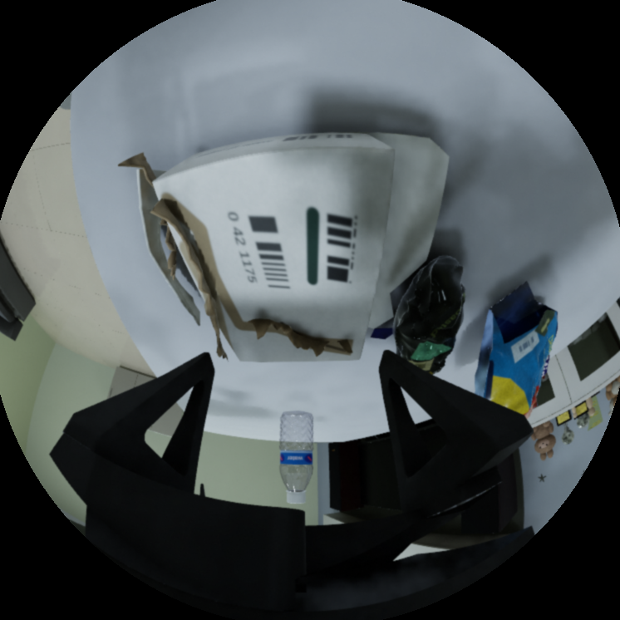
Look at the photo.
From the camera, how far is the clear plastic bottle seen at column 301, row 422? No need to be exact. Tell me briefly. It's about 0.33 meters away.
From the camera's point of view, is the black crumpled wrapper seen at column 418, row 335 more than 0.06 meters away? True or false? true
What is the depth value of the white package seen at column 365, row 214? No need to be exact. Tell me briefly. 0.05 meters from the camera.
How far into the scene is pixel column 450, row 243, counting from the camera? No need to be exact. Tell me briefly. 0.09 meters, roughly.
